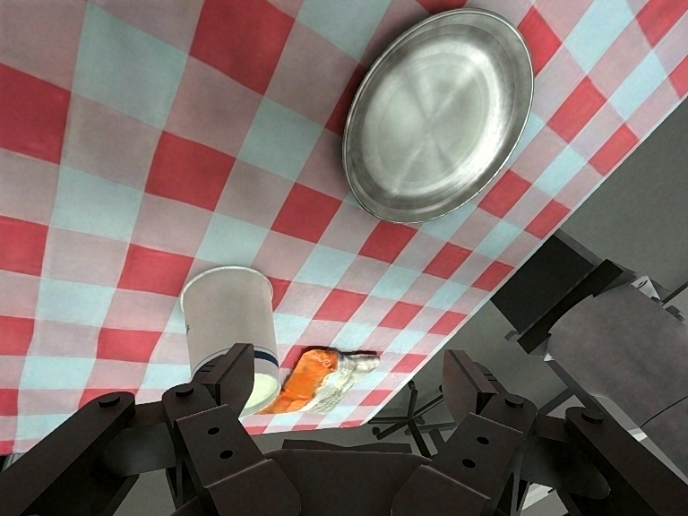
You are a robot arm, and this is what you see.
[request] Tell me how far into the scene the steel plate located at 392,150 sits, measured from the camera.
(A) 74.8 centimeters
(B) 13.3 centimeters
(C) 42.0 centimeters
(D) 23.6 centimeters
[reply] (D) 23.6 centimeters
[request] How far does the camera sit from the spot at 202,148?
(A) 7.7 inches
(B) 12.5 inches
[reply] (A) 7.7 inches
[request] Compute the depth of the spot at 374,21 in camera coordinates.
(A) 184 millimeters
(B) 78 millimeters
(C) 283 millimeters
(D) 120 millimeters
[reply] (A) 184 millimeters
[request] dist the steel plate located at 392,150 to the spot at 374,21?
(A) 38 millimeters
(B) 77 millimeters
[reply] (B) 77 millimeters
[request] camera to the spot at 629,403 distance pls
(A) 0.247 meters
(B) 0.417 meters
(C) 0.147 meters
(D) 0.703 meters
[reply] (B) 0.417 meters
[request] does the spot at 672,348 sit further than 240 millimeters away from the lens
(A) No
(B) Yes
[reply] (B) Yes
